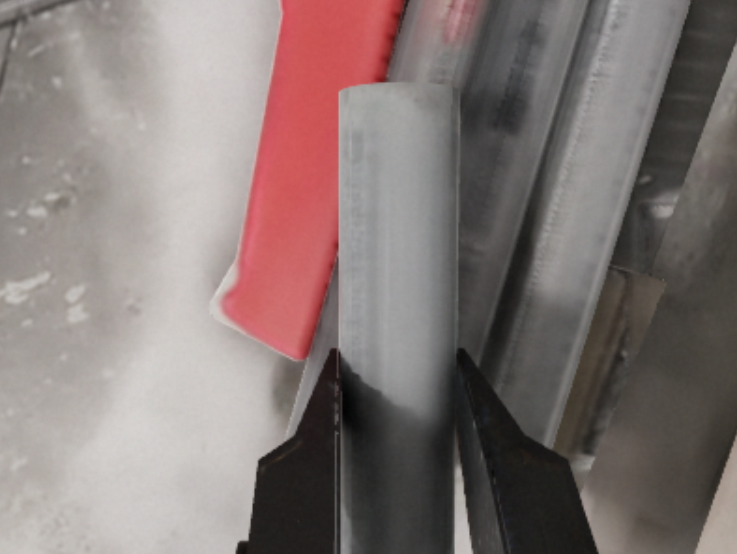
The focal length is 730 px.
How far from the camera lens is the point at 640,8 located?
177 millimetres

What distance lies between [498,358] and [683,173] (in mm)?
70

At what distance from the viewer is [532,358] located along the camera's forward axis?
0.18 meters

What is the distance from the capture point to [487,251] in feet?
0.60

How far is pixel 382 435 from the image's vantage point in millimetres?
127

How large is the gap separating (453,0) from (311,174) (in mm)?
54

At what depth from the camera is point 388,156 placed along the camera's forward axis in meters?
0.12

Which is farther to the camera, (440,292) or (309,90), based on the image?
(309,90)

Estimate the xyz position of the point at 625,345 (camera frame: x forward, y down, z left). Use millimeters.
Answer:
(206, 19, -71)

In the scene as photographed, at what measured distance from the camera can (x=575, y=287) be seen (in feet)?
0.60

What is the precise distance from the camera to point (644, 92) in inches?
7.08

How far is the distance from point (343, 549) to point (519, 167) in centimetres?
9.9

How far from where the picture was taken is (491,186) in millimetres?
181

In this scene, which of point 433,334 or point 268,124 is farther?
point 268,124

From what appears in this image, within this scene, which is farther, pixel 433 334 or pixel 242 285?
pixel 242 285

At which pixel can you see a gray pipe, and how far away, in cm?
(633,23), 17.8 cm

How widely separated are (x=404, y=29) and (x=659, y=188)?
0.08m

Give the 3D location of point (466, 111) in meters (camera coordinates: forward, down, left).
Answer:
(0.188, -0.042, -0.025)
